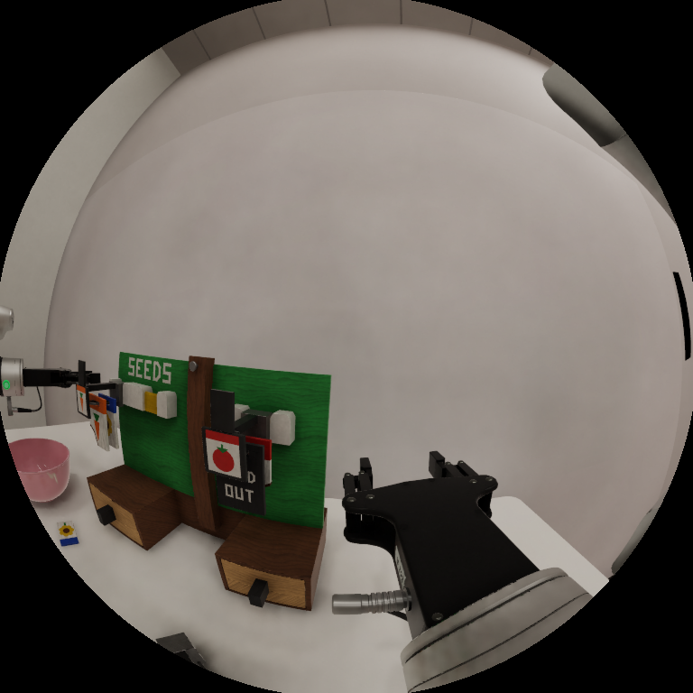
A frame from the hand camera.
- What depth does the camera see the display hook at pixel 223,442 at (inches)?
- 6.1 inches
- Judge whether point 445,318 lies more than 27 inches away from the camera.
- No
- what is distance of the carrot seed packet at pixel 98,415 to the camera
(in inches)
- 7.4 inches
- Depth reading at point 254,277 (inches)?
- 18.4 inches
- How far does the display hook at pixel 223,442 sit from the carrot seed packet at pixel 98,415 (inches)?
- 9.2 inches
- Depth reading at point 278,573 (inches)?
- 5.7 inches
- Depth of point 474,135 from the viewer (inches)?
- 17.6 inches
